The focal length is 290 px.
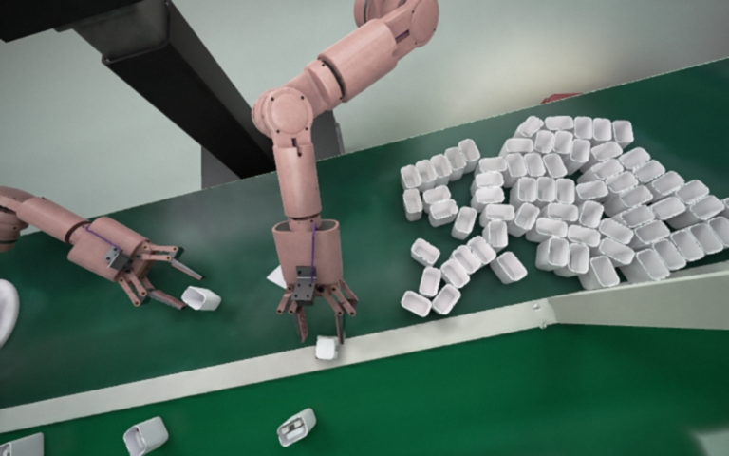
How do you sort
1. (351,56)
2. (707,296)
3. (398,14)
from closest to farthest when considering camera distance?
(707,296) < (351,56) < (398,14)

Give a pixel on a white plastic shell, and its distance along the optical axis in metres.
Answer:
[153,429], 0.467 metres

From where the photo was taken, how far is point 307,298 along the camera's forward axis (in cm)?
36.8

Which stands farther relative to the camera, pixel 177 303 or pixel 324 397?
pixel 177 303

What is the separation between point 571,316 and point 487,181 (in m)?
0.247

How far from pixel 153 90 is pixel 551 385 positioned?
3.021ft

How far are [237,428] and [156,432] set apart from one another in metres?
0.131

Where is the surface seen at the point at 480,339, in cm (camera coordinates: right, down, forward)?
(18.8, 18.0, 46.2)

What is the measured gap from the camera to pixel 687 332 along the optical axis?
0.426m

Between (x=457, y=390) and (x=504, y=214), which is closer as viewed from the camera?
(x=457, y=390)

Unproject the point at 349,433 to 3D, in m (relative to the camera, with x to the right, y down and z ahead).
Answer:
(-0.023, 0.322, 0.448)

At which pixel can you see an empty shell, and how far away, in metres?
(606, 271), 0.432 metres

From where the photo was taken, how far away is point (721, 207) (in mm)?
423

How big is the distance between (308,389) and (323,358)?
2.61 inches

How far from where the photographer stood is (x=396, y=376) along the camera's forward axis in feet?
1.519

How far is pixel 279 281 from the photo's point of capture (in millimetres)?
526

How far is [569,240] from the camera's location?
1.442 ft

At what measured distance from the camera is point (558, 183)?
0.481m

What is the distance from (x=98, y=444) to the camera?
49.6cm
